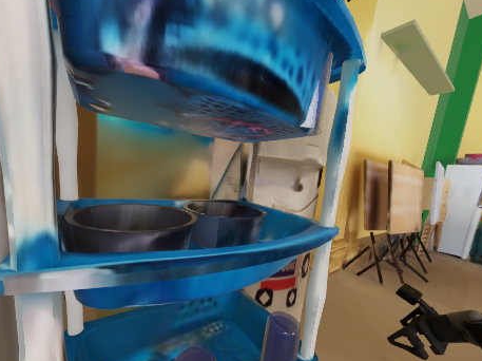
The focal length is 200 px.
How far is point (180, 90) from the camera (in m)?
0.198
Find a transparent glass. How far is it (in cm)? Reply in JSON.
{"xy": [274, 355], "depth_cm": 36.8}
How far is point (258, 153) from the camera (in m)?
0.561
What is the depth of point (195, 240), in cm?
37.0
